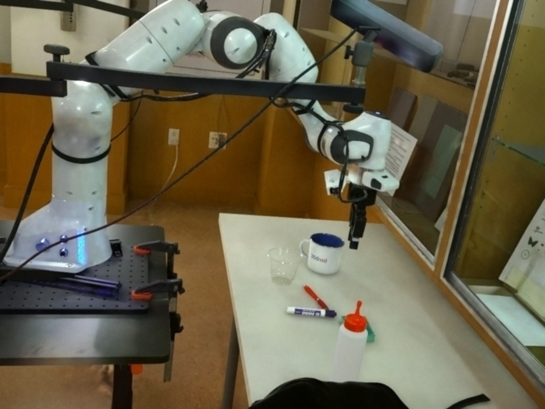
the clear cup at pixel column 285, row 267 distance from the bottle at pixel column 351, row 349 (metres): 0.46
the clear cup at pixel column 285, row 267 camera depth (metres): 1.52
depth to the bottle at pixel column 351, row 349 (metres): 1.08
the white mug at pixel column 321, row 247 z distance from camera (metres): 1.62
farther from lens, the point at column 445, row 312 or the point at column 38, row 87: point at column 445, row 312
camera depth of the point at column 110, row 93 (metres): 1.20
